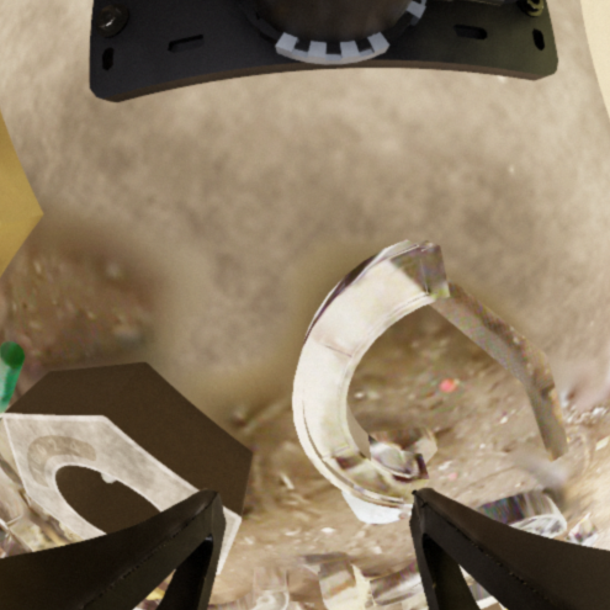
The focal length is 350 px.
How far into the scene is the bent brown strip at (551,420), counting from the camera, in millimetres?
~169 millimetres

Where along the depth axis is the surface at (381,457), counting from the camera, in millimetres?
~152 millimetres

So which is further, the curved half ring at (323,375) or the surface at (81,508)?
The surface at (81,508)

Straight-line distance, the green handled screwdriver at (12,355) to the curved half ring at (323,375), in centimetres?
~17.8 centimetres

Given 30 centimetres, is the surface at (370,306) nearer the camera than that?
Yes

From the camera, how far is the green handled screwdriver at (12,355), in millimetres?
~152 millimetres

